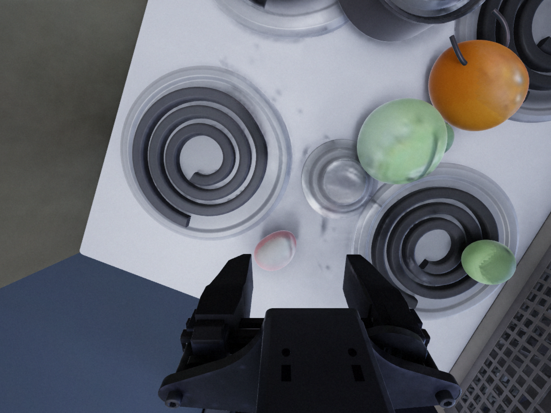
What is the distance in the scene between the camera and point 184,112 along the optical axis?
181 mm

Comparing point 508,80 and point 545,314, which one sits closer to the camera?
point 508,80

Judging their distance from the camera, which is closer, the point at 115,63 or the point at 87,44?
the point at 87,44

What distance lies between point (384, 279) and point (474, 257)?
9.2 centimetres

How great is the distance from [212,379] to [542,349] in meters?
0.27

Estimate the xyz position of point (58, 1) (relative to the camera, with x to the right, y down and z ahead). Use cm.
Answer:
(-10.4, -9.9, 12.7)

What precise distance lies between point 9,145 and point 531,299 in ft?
1.21

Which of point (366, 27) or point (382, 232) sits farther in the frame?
point (382, 232)

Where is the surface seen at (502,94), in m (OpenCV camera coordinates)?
(0.124, -0.061, 0.135)

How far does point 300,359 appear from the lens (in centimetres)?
6.0

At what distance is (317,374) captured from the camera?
0.185 ft

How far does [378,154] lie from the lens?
5.87 inches

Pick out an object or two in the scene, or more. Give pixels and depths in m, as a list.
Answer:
- orange toy vegetable (487,81): 0.137 m
- green toy lime (490,258): 0.159 m
- pale green toy vegetable (396,143): 0.140 m

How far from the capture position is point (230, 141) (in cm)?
18.9

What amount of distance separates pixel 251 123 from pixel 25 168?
131 millimetres

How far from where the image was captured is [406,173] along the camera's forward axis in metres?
0.15

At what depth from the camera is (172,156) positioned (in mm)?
188

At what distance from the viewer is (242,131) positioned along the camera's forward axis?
183mm
